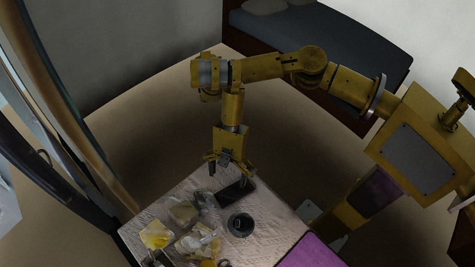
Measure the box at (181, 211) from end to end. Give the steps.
Physical size: about 10.1 cm
Opposite edges: (175, 204), (192, 224)
Apparent size = sqrt((192 - 175)^2 + (224 - 204)^2) = 26 px
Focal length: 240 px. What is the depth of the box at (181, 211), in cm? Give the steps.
Distance from the camera = focal length * physical size / apparent size = 240 * 10.1 / 26 = 93.2 cm
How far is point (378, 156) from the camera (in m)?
0.695
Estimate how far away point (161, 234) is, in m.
0.831
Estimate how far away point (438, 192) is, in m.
0.555
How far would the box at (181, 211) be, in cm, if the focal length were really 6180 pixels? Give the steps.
Distance from the camera = focal length * physical size / apparent size = 6180 * 10.1 / 26 = 2400.7 cm
